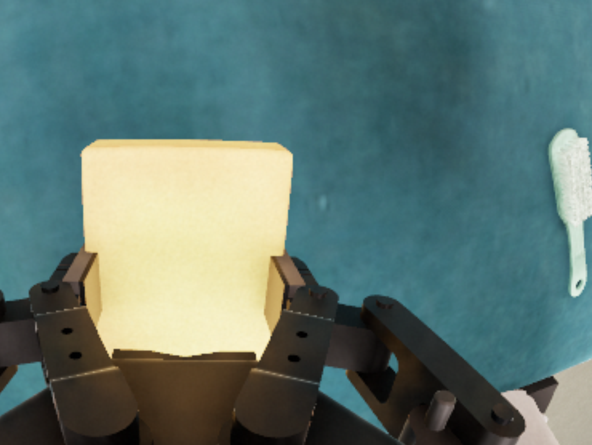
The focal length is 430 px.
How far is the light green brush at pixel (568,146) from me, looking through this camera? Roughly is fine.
0.28 m

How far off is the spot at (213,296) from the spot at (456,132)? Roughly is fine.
0.20 m

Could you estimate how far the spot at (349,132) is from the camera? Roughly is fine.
0.25 m

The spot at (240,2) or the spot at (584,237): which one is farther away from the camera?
the spot at (584,237)

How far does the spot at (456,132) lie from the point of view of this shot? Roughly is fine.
0.27 m

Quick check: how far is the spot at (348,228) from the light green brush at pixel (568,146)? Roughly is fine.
0.19 m

